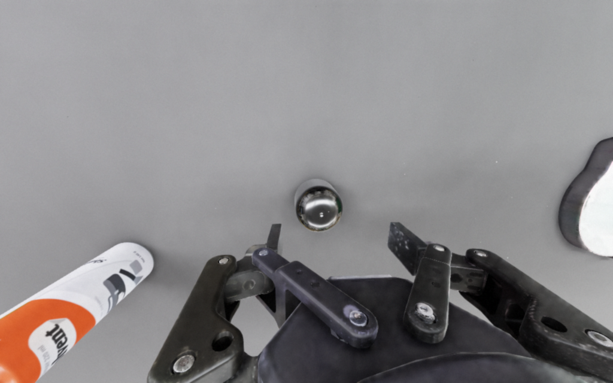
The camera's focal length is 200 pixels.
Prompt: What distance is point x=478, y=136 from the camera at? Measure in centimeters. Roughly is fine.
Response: 25cm

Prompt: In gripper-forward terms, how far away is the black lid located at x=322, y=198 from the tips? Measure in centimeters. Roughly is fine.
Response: 4cm

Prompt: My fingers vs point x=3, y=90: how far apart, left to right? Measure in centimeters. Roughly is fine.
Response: 32cm to the left

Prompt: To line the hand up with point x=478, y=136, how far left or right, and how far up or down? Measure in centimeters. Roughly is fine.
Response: 19cm to the right, then 7cm up

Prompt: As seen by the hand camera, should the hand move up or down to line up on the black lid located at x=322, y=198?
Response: Up

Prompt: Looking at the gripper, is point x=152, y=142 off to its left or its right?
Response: Left

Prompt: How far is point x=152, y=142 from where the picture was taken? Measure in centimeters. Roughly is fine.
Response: 22cm

